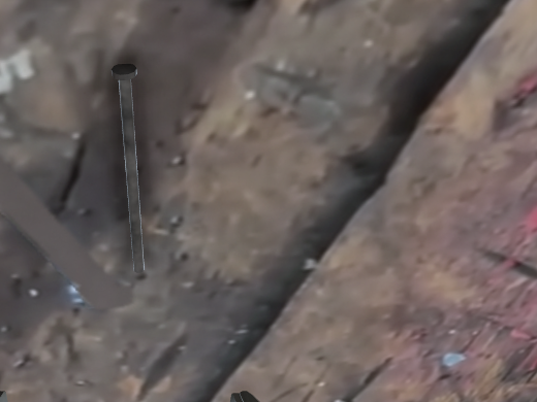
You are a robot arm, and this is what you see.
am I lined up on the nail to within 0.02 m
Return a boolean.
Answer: False
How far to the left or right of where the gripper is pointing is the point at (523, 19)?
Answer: 0.062 m right
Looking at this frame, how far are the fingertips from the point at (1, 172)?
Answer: 0.041 m
